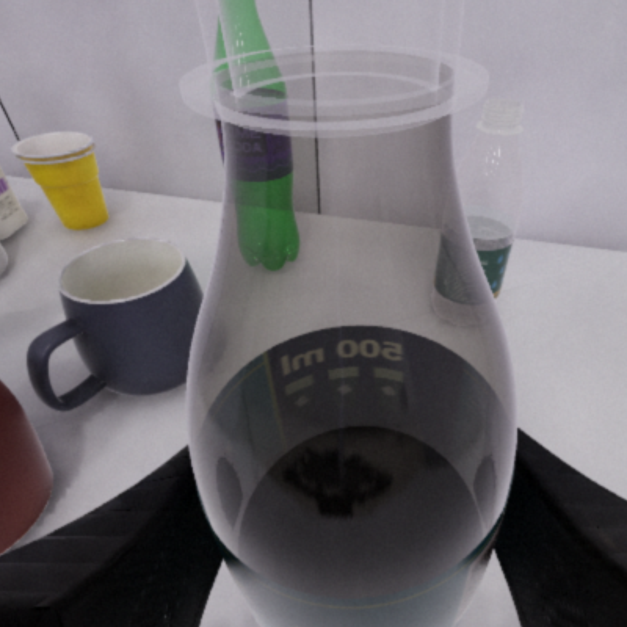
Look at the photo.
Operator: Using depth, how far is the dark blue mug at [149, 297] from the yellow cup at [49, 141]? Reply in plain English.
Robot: Looks like 35.5 cm.
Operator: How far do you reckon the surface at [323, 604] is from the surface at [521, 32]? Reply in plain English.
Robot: About 47.4 cm.
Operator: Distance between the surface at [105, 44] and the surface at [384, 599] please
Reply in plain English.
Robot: Best guess: 61.4 cm.
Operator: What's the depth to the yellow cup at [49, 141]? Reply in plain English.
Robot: The depth is 53.9 cm.
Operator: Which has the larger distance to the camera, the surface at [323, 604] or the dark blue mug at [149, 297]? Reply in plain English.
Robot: That's the dark blue mug at [149, 297].
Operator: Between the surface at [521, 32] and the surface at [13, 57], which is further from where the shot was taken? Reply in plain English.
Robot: The surface at [13, 57] is farther.
